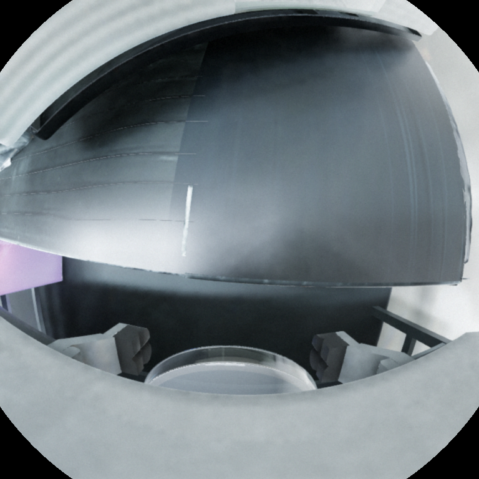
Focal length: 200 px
The fingertips would come level with the spot at pixel [71, 270] after a forward move of 5.9 inches.
In the wrist camera view, aligning the jaws with the spot at pixel [71, 270] takes a move of 9.8 inches to the left and 0.2 inches up.
Compared with the jaws, the spot at pixel [274, 345] is off to the right.
Measured sideways from the fingers, the position of the spot at pixel [290, 330] is 2.8 inches to the right.
